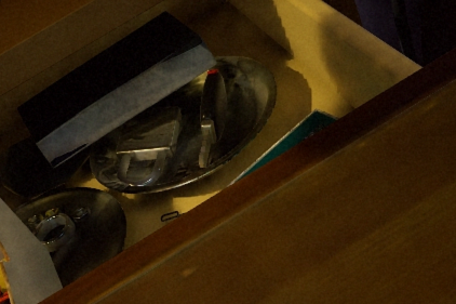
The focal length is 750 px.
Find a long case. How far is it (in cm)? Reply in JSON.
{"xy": [162, 45], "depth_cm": 49.4}
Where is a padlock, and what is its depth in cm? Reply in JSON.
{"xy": [142, 130], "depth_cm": 48.2}
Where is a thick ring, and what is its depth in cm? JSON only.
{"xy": [66, 233], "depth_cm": 45.0}
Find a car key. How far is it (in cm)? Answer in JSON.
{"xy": [211, 119], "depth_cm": 43.8}
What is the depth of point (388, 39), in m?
0.988
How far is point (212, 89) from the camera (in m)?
0.450
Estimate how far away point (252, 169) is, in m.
0.422
